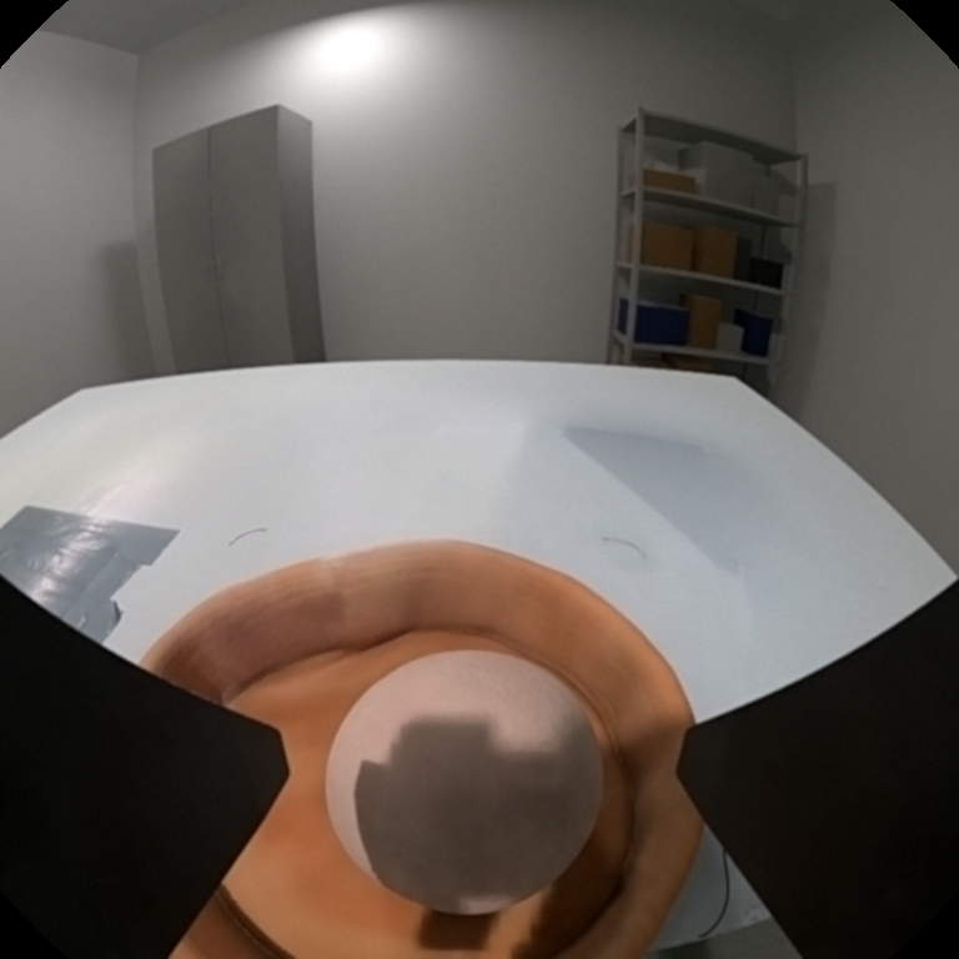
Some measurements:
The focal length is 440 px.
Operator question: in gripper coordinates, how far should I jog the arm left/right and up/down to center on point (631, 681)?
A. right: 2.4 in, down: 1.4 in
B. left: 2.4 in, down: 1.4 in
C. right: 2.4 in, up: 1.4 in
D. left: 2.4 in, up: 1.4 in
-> A
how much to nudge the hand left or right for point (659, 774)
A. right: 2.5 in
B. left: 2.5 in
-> A
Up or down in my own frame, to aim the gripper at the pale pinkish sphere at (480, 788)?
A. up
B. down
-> B
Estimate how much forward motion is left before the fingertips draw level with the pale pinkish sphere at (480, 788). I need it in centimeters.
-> 1.4 cm.
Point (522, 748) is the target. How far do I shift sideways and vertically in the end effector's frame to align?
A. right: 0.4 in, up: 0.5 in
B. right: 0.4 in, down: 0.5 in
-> B
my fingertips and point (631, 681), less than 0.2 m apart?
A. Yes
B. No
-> A
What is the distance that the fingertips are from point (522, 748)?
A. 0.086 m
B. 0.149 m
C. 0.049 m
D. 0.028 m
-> D
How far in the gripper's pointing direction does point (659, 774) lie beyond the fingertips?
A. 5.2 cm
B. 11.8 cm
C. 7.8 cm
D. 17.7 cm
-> A
